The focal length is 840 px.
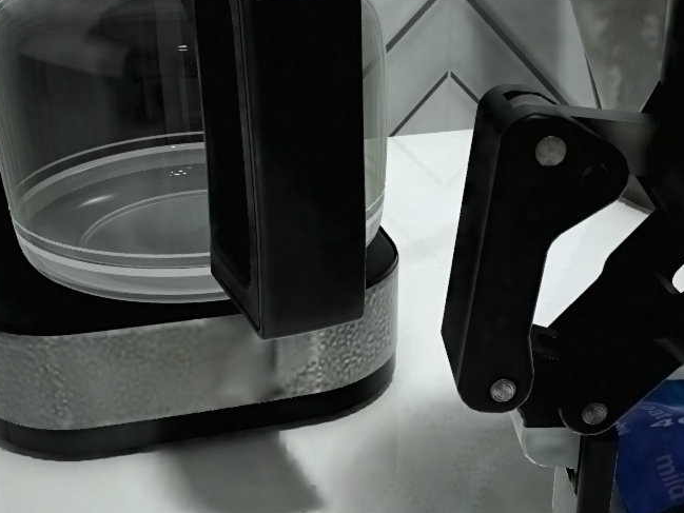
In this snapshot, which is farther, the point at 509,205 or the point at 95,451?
the point at 95,451

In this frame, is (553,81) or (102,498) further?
(553,81)

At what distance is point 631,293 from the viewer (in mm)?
166

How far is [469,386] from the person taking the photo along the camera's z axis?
0.524 ft

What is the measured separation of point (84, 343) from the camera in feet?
0.80

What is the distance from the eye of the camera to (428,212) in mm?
450

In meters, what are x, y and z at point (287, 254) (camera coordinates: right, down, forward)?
(-0.012, 0.000, 0.190)

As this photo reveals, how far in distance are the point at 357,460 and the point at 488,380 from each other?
108mm

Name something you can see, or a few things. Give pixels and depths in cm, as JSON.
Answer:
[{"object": "coffee pot", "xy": [128, 145], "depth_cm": 21.7}]

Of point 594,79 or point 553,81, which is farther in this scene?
point 553,81

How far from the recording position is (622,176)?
14.4cm

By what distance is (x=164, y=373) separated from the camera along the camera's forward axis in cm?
25.3

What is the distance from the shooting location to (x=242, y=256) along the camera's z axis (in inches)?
8.68

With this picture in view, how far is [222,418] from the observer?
0.27 meters

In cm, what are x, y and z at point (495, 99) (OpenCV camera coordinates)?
(2.9, -2.9, 15.6)

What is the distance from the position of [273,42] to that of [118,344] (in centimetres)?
11.4

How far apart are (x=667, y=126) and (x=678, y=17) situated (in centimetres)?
1.9

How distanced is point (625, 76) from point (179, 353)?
0.29 m
